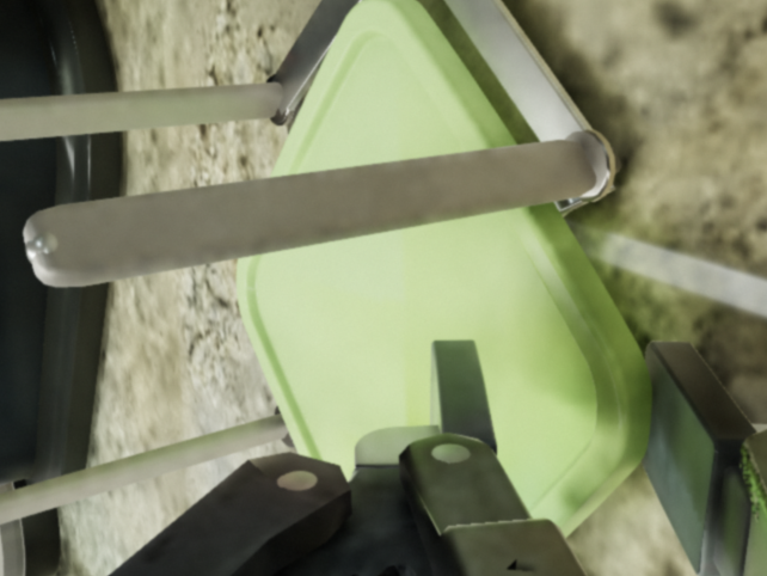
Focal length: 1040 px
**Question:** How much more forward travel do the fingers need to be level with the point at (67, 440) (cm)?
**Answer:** 24 cm

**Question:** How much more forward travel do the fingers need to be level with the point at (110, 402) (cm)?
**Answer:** 23 cm

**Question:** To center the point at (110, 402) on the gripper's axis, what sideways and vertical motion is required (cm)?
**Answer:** left: 14 cm and down: 11 cm

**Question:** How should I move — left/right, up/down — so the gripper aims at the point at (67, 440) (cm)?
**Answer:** left: 16 cm and down: 13 cm

